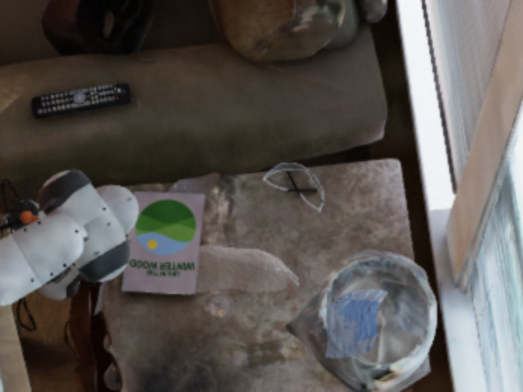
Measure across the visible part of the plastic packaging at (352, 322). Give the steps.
Actual size ~ 10.1 cm
Opposite edges: (327, 316), (376, 328)
Size in the image = sqrt((376 - 327)**2 + (328 - 316)**2) = 50 px
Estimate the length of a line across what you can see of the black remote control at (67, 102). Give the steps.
Actual size ~ 20.9 cm
Opposite edges: (31, 108), (131, 93)
Size in the image = sqrt((131 - 31)**2 + (108 - 93)**2) = 101 px
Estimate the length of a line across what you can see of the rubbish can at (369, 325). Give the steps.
Actual size ~ 27.5 cm
Opposite edges: (329, 373), (419, 266)
Size in the image = sqrt((419 - 329)**2 + (373 - 266)**2) = 140 px
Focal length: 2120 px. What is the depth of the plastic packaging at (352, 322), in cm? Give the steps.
Distance = focal length * actual size / size in the image = 2120 * 10.1 / 50 = 428.2 cm
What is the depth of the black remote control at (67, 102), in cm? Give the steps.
Distance = focal length * actual size / size in the image = 2120 * 20.9 / 101 = 438.7 cm
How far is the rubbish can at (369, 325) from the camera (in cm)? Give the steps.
Distance = focal length * actual size / size in the image = 2120 * 27.5 / 140 = 416.4 cm
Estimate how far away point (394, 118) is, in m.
5.177
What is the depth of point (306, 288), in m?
4.436
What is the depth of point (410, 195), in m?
5.104
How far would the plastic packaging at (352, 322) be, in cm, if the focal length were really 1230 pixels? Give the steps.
Distance = focal length * actual size / size in the image = 1230 * 10.1 / 50 = 248.5 cm
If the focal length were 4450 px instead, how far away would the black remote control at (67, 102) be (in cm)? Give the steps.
Distance = focal length * actual size / size in the image = 4450 * 20.9 / 101 = 920.8 cm
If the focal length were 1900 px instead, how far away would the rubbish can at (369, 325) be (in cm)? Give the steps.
Distance = focal length * actual size / size in the image = 1900 * 27.5 / 140 = 373.2 cm
